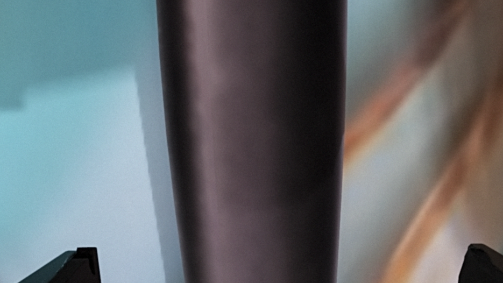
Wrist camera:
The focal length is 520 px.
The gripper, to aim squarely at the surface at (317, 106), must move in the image up.
